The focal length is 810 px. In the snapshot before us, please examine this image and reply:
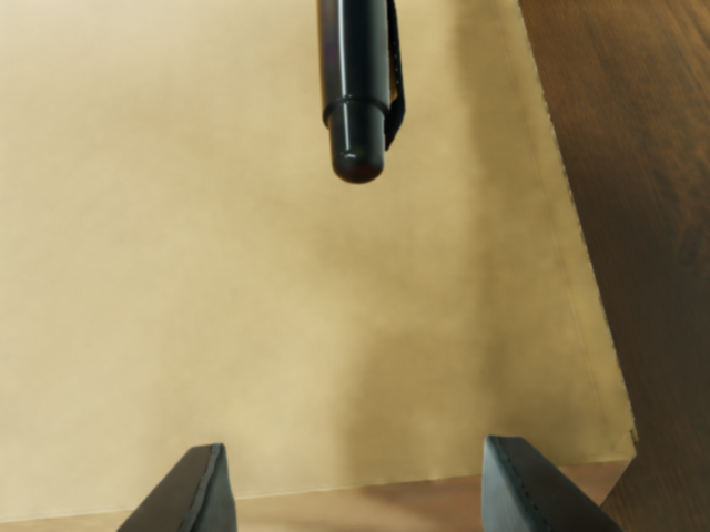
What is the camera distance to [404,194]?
168 millimetres

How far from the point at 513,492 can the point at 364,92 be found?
2.60 inches

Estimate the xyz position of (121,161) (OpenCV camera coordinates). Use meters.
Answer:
(-0.050, -0.023, 0.174)

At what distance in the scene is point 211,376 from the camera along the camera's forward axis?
14.9 cm

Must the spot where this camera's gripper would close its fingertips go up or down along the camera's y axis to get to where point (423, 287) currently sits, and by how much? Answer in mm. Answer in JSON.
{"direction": "up", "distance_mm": 23}

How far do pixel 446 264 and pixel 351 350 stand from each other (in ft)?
0.086

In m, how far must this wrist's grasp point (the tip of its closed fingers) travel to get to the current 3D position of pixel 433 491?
0.046

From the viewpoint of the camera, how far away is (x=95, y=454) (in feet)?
0.465

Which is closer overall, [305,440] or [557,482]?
[557,482]

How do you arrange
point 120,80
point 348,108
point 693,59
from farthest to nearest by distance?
point 693,59 > point 120,80 > point 348,108

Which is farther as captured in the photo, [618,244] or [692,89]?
[692,89]

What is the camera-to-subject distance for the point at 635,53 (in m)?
0.328

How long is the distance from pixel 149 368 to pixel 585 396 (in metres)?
0.080

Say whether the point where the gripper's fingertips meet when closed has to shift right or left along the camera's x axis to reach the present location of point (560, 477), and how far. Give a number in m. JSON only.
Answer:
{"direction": "right", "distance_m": 0.021}

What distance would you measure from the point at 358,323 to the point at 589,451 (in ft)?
0.155

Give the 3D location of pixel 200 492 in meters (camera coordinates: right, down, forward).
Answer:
(-0.016, 0.023, 0.083)

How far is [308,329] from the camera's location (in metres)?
0.153

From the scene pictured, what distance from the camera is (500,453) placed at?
93mm

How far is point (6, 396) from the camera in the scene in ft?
0.484

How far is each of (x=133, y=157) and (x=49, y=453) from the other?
65 millimetres

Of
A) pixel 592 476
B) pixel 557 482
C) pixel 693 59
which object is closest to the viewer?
pixel 557 482

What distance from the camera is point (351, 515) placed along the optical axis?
0.494 ft

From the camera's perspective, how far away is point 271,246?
162 millimetres

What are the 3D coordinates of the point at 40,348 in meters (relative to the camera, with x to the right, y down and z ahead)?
(-0.059, 0.016, 0.152)

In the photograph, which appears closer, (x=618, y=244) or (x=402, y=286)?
(x=402, y=286)

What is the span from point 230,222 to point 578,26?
0.744ft

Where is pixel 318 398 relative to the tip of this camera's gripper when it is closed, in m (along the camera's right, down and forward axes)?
(-0.007, -0.004, 0.045)
